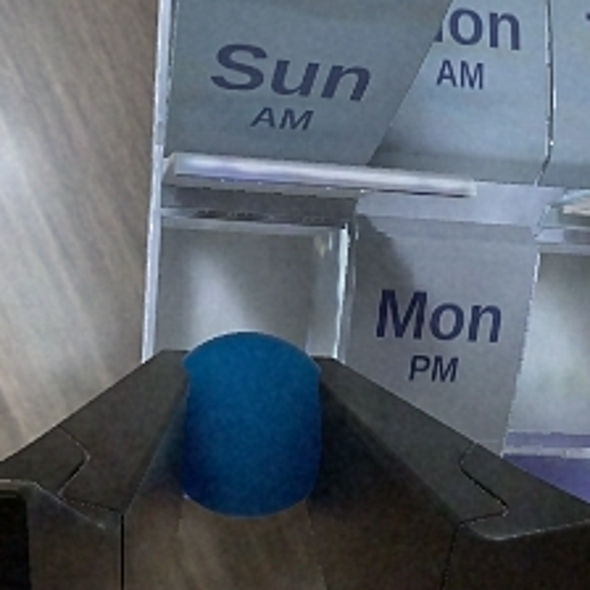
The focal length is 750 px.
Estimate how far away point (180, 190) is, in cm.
11.5
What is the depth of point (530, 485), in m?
0.066
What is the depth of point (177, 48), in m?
0.091
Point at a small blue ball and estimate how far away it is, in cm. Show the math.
Location: (248, 438)
Edge pixels: (251, 331), (251, 518)
Apparent size = 518 − 331 = 187 px
Actual size ≈ 2.4 cm
Depth = focal length × actual size / apparent size = 750 × 2.4 / 187 = 9.6 cm
